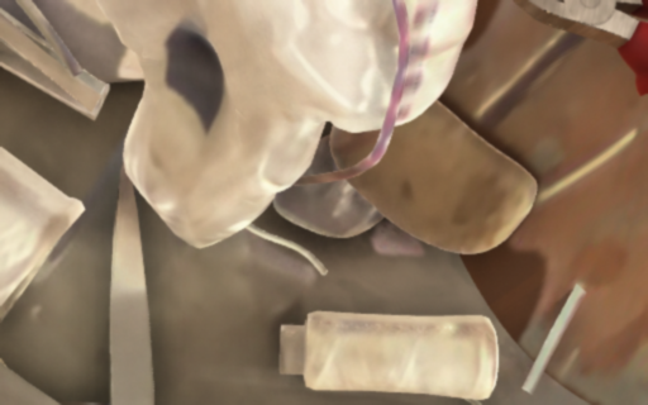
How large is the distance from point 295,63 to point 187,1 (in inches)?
1.75

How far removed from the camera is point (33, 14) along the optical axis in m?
0.419

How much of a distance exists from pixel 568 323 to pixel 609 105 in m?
0.096

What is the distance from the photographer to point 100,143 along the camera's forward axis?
0.463m

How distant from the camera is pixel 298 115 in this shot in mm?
420

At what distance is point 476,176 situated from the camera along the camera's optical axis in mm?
463

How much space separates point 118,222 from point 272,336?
0.247 feet

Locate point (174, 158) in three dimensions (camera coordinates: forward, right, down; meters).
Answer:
(0.415, -0.052, -0.015)

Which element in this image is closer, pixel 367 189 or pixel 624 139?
pixel 367 189

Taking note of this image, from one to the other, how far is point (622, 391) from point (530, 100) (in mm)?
125

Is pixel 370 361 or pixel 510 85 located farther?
pixel 510 85

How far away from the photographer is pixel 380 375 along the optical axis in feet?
1.433

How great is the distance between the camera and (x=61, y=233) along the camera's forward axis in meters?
0.398

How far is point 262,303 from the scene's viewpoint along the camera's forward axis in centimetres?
46.3

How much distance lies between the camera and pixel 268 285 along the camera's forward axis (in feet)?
1.524

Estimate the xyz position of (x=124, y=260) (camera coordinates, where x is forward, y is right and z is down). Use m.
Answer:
(0.437, -0.073, 0.021)

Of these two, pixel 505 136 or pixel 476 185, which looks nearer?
pixel 476 185

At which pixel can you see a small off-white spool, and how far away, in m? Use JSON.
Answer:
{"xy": [342, 365], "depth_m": 0.434}

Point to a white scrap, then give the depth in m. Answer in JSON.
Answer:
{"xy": [547, 353], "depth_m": 0.471}
